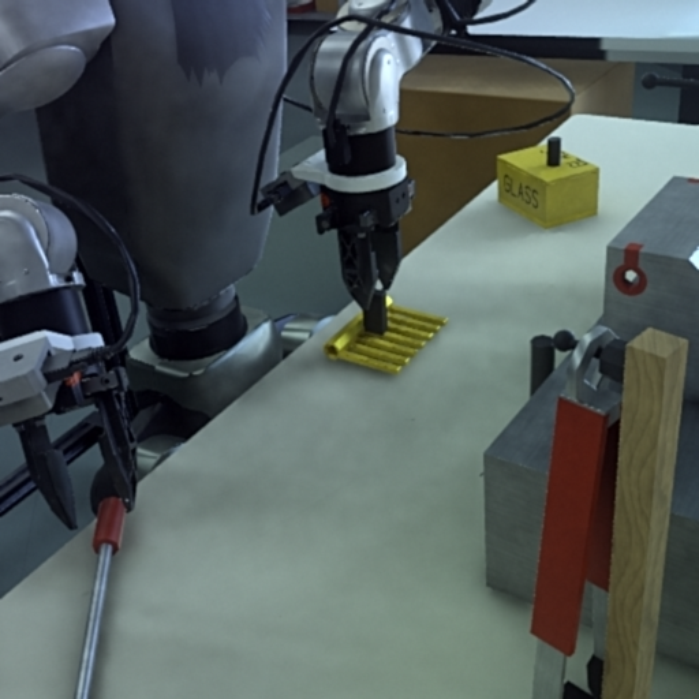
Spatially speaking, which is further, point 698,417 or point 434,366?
point 434,366

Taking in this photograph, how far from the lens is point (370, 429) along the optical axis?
694 mm

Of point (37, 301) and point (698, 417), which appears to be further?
point (37, 301)

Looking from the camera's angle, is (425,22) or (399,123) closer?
(425,22)

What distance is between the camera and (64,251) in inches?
23.85

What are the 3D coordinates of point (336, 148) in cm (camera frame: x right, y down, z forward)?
(-0.9, -14.6, 68.6)

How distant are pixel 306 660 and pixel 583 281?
0.478 meters

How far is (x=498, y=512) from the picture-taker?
51.2cm

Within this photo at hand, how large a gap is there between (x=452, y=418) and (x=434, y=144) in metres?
1.449

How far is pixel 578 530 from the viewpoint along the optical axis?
34.6cm

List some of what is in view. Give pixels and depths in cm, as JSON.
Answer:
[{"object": "box", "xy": [542, 193], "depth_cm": 95.0}, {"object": "wooden post", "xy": [651, 361], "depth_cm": 29.8}]

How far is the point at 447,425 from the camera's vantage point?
27.17 inches

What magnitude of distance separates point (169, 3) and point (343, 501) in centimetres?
36.8

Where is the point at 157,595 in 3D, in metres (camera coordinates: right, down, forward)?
(-0.115, 0.148, 0.567)

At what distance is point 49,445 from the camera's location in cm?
61.8

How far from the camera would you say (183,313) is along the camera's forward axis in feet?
2.815

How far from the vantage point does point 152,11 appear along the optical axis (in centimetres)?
65.6

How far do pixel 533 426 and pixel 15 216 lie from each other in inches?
13.12
